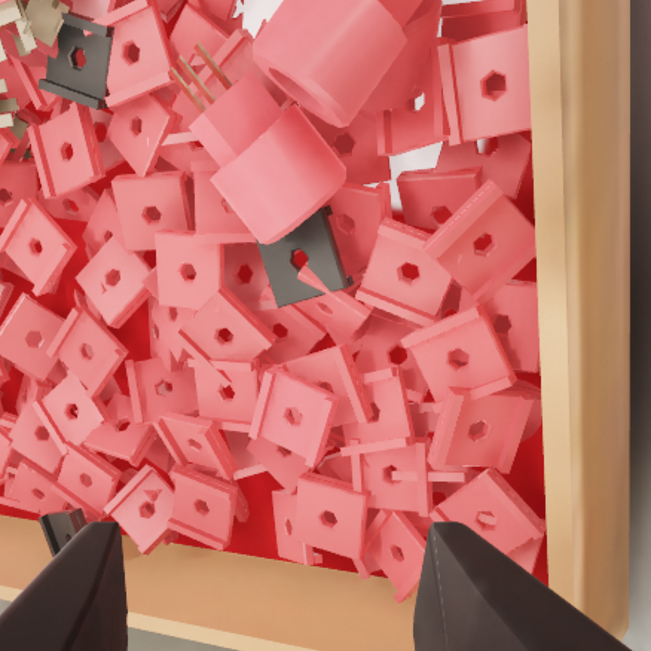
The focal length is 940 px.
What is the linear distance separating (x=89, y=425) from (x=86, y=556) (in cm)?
12.7

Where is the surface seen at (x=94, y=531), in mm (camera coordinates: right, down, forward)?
(-20, 18, 78)

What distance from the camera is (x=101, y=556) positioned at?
0.07 m

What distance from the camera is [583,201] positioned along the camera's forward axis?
130 mm

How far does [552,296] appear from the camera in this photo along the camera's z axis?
0.12m

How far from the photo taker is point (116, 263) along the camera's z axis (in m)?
0.18

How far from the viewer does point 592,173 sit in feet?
0.43

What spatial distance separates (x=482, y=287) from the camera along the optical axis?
0.506 ft

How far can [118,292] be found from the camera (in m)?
0.18

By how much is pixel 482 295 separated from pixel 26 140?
0.10 metres

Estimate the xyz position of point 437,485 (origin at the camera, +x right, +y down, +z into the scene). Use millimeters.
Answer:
(20, 29, 170)

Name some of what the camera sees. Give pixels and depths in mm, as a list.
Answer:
- red electrical connector (263, 165): 143 mm

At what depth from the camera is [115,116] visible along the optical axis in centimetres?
17.8

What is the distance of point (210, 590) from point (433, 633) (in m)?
0.11
